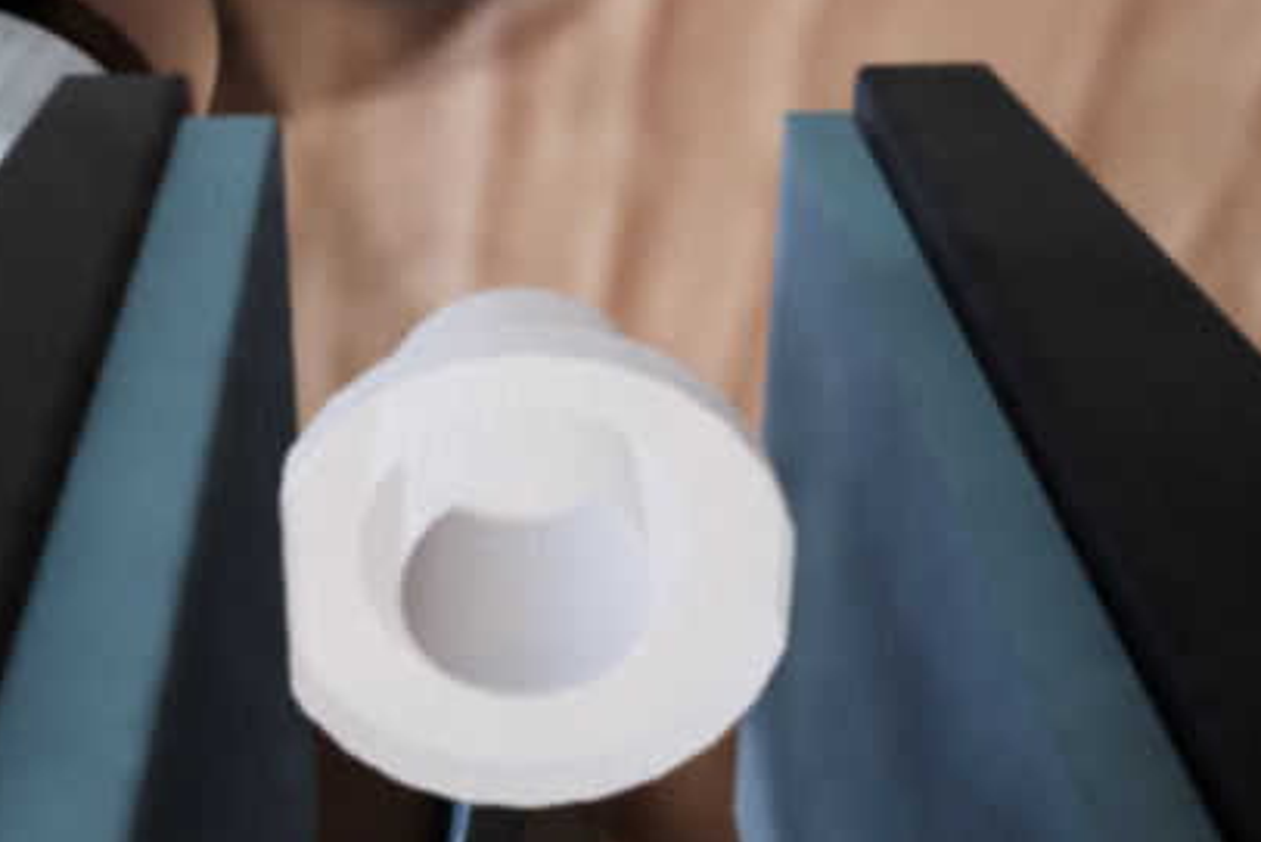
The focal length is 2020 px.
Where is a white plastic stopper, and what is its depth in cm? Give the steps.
Pixel: (479, 616)
Edges: (524, 289), (553, 804)
Size in pixels = sqrt((553 - 524)^2 + (804 - 289)^2) = 516 px
True size: about 1.8 cm
Depth = focal length * true size / size in pixels = 2020 * 1.8 / 516 = 7.0 cm
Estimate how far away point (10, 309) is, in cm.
4.9
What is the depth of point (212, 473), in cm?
4.5
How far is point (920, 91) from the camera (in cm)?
6.1
